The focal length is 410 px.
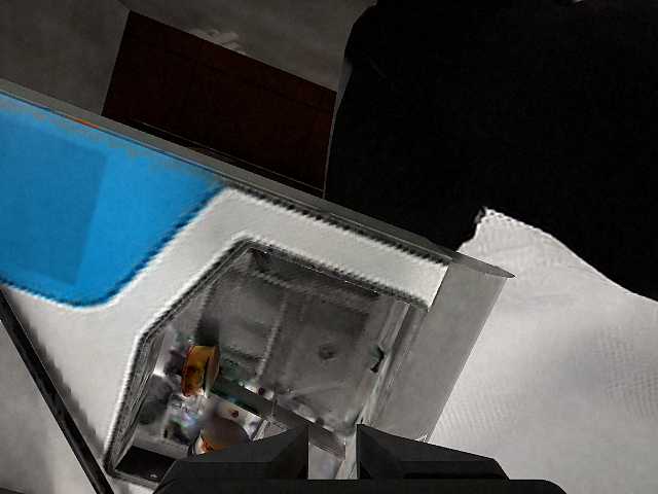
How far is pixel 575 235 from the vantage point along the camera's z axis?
0.25 meters

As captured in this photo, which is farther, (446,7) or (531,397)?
(531,397)

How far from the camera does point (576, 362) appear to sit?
295 mm

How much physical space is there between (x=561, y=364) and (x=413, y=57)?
237 mm

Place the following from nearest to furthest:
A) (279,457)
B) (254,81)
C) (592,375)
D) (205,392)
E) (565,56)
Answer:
(279,457)
(205,392)
(565,56)
(592,375)
(254,81)

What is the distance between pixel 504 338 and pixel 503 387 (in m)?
0.04

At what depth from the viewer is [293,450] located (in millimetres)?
100

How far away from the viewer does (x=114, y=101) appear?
2.834ft

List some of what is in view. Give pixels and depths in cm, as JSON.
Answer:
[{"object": "orange bobbin", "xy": [200, 381], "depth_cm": 15.4}]

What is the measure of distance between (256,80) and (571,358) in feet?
2.56

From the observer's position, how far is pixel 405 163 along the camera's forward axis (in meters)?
0.26

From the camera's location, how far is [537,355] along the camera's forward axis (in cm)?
29.1

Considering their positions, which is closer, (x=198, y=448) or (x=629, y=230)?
(x=198, y=448)

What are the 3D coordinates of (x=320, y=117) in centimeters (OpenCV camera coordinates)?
(-1.9, -27.7, 86.9)

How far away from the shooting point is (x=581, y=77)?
0.727 feet

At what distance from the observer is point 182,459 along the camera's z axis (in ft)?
0.25

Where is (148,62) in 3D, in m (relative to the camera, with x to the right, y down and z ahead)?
(-0.377, -0.386, 0.848)

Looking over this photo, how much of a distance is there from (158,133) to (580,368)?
828mm
